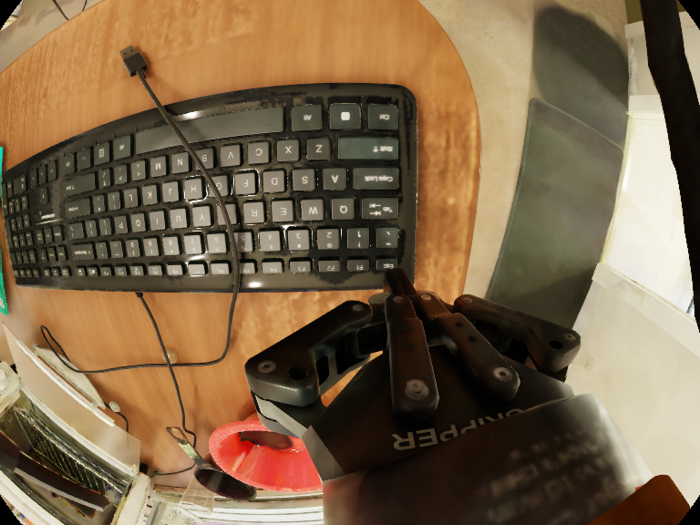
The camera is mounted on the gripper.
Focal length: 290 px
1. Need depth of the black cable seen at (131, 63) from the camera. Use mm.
137 millimeters.
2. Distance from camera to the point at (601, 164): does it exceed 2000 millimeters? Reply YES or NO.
NO.
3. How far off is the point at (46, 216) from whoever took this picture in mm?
165 millimeters.
